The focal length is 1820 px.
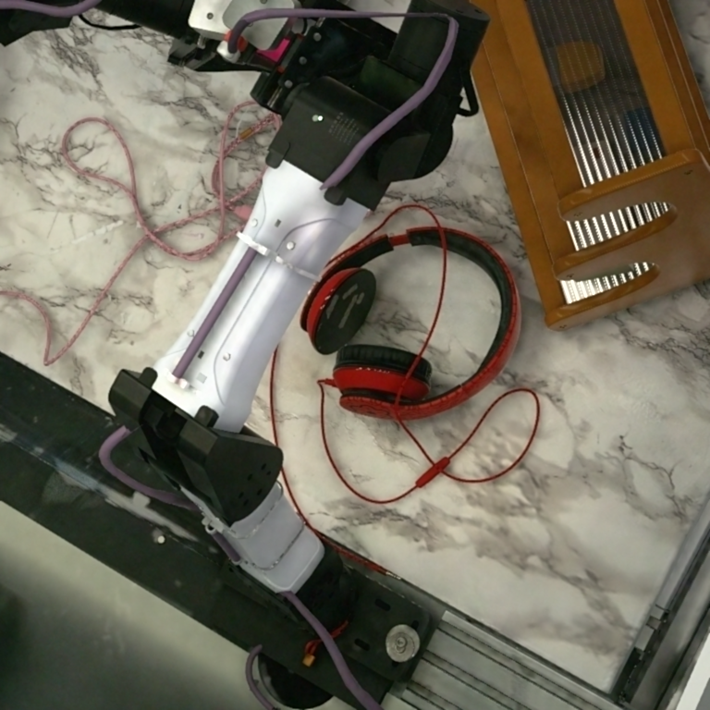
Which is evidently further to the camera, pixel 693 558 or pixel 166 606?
pixel 166 606

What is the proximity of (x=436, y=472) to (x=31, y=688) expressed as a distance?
451mm

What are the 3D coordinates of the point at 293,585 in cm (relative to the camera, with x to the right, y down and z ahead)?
(-5.0, 18.8, 148.0)

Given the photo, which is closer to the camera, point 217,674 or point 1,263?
point 217,674

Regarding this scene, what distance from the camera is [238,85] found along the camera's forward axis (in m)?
1.789

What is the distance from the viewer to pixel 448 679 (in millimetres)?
1605

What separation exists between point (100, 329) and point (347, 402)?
310mm

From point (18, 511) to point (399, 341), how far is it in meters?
0.420

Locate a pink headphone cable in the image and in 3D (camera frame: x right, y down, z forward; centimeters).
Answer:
[246,213], at (-10.4, -13.6, 174.9)

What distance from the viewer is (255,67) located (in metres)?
1.588

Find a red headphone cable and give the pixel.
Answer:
(434,473)

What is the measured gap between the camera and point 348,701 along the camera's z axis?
5.314 feet

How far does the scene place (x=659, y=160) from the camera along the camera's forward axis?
1300 mm

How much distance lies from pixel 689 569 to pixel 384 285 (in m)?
0.382

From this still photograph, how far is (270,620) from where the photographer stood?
166.0 centimetres

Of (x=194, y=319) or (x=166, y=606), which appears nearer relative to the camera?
(x=194, y=319)

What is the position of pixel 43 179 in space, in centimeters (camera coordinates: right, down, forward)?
(-31.6, -17.8, 184.9)

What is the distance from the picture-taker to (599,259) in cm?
145.0

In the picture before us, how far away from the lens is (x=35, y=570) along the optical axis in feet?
5.792
